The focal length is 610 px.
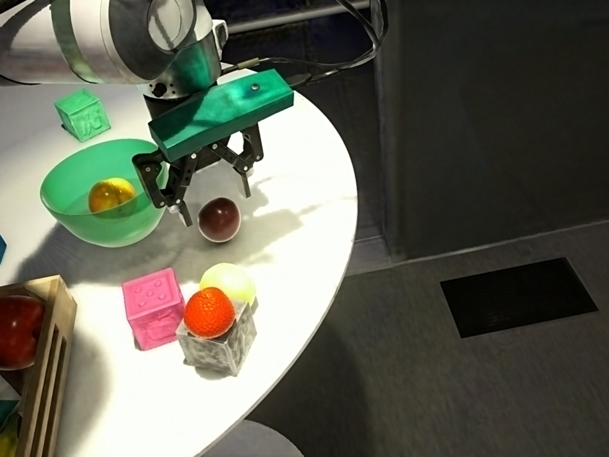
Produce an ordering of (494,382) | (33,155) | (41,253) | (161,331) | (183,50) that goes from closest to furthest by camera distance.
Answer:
1. (183,50)
2. (161,331)
3. (41,253)
4. (33,155)
5. (494,382)

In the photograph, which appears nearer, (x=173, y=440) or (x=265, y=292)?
(x=173, y=440)

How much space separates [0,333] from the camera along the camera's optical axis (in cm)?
58.2

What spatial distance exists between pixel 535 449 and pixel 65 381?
1352 mm

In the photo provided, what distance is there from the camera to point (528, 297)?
194.6 centimetres

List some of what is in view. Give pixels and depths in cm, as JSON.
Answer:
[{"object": "dark red plum", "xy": [215, 216], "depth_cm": 70.8}, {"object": "pink block", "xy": [156, 325], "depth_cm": 61.4}, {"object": "green block", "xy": [89, 123], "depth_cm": 94.0}, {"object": "round fruit", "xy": [212, 307], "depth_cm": 53.5}]

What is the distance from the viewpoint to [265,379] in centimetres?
58.8

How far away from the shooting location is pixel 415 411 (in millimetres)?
1703

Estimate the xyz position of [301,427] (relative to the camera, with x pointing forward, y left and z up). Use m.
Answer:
(1.710, 0.009, -0.561)

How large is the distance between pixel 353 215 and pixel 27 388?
0.40m

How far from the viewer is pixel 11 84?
0.51 meters

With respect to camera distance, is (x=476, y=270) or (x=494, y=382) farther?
(x=476, y=270)

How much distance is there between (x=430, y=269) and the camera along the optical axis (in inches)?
82.23

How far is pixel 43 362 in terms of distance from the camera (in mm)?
571

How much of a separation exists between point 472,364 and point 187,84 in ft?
4.81

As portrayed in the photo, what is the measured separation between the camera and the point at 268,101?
0.56m

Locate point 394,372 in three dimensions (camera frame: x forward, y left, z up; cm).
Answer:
(180.5, -26.7, -42.8)

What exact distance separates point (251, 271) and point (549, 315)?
1.46 metres
